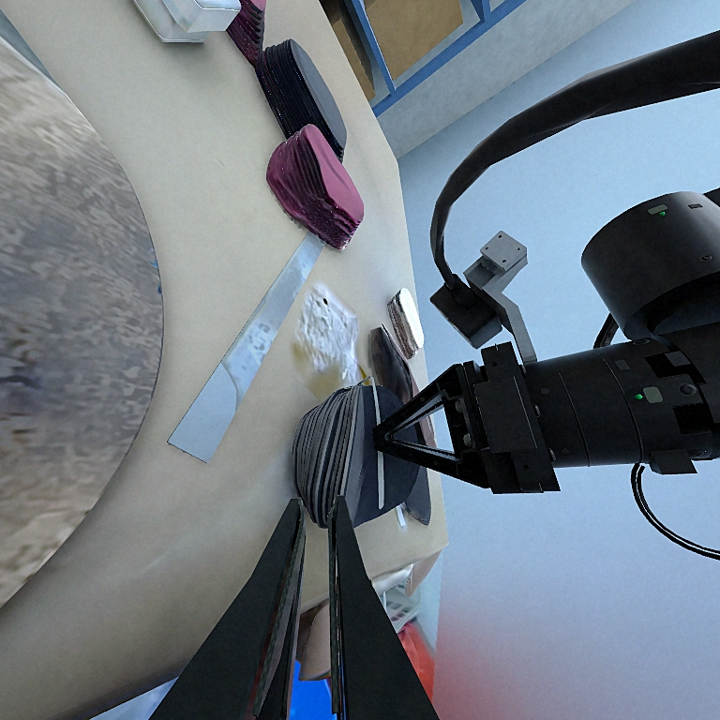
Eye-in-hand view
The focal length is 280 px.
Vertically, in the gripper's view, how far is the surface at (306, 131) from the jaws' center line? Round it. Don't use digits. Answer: seventeen centimetres up
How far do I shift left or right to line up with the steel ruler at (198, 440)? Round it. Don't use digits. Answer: seven centimetres to the left
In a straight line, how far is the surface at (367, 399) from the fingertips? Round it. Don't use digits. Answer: eleven centimetres
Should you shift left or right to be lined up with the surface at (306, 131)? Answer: left
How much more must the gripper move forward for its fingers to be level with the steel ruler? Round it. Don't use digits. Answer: four centimetres
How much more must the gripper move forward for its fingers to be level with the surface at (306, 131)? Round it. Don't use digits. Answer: twenty-eight centimetres
